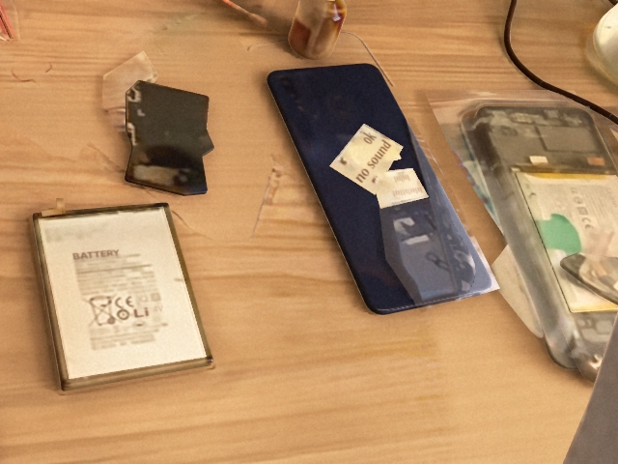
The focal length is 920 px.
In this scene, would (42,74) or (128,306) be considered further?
(42,74)

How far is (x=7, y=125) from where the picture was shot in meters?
0.425

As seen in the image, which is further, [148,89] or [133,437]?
[148,89]

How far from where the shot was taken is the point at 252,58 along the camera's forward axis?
49.6 centimetres

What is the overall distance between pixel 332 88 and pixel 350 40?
5.0 cm

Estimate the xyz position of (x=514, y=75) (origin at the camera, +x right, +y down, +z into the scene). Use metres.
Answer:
(0.122, -0.093, 0.548)

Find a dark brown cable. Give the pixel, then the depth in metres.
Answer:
(511, 14), 0.572 metres

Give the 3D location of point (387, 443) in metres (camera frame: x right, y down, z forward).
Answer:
(0.033, 0.087, 0.379)

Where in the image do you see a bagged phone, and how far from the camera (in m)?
[576,276], 0.441 m

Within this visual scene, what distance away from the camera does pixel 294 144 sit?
464mm

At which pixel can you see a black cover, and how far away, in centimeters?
(176, 131), 44.4 centimeters

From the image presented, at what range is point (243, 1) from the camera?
52.3 centimetres

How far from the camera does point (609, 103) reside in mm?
556

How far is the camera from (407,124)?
491mm

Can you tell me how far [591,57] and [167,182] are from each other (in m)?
0.302

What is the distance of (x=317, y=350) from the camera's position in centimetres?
39.7

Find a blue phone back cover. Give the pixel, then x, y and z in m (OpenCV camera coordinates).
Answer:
(407, 189), at (0.050, -0.021, 0.462)

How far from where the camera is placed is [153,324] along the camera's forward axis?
376mm

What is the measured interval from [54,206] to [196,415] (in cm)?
11.6

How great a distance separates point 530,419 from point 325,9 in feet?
0.763

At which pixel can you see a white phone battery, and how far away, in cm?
(105,261), 38.8 cm

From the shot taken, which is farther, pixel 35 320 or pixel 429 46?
pixel 429 46

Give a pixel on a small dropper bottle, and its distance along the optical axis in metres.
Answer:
(323, 19), 0.485 metres
